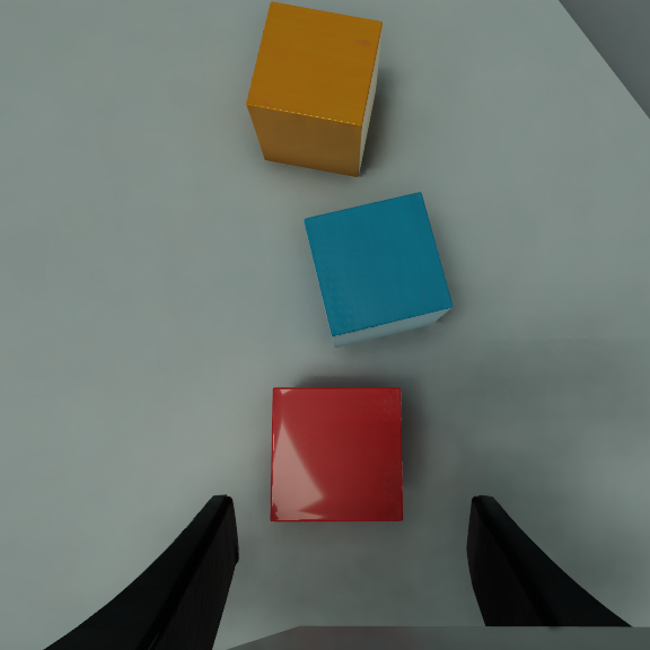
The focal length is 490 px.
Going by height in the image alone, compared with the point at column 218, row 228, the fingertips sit lower.
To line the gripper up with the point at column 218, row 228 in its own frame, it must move 0.069 m up.
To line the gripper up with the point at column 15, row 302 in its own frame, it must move 0.042 m up.
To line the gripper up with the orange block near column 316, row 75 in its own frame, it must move 0.122 m up.
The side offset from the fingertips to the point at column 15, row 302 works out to 0.132 m to the left.
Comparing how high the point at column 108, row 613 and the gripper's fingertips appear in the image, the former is lower.
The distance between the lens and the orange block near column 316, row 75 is 0.165 m.
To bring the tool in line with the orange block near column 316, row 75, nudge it left.
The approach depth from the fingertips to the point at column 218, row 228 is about 0.087 m.
